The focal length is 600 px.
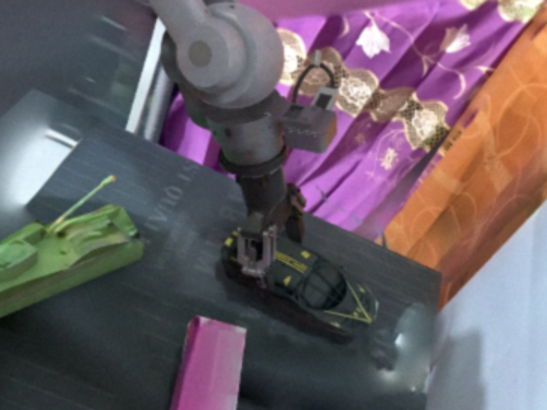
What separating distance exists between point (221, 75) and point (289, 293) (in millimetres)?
292

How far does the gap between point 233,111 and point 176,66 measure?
68mm

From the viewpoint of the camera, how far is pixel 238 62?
0.51m

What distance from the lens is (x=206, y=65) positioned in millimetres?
513

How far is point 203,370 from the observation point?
0.57 m

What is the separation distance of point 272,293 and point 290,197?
0.378 ft

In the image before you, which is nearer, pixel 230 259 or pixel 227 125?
pixel 227 125

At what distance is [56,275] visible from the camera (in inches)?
26.58

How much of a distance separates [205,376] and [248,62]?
0.29 metres

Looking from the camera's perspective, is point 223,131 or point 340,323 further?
point 340,323

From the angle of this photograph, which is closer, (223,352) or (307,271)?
(223,352)

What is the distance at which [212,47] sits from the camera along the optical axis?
507mm

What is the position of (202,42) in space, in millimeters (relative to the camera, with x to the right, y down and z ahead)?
(-59, -136, 510)

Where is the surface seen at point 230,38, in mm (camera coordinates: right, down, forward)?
(-35, -140, 505)

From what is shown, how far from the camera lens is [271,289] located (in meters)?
0.69

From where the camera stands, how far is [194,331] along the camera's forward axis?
23.28 inches

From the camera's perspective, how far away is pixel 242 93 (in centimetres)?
52.8
